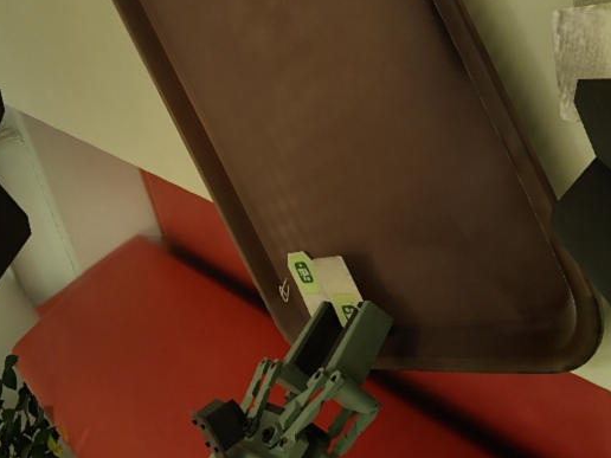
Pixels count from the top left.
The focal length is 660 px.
From the lens, point (185, 100) is about 52.2 centimetres away.
From the lens, point (352, 184) is about 40.6 centimetres away.
From the lens, point (493, 131) is about 30.4 centimetres away.
From the lens, point (304, 440) is about 36.6 centimetres away.
